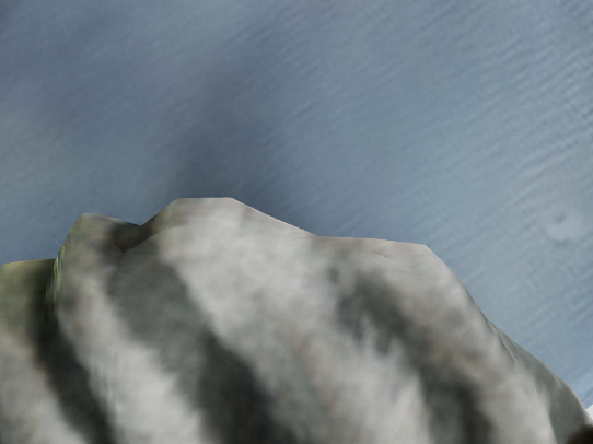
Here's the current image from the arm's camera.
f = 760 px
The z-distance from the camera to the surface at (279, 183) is 15.4 centimetres.
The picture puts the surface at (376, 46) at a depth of 16.0 centimetres.
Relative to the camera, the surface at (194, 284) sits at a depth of 8.1 centimetres.
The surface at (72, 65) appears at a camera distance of 15.4 centimetres.
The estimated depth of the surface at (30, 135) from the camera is 15.2 centimetres.
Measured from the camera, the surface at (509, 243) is 15.6 centimetres away.
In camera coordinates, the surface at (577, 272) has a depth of 15.7 centimetres.
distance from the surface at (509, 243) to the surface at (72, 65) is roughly 9.7 centimetres
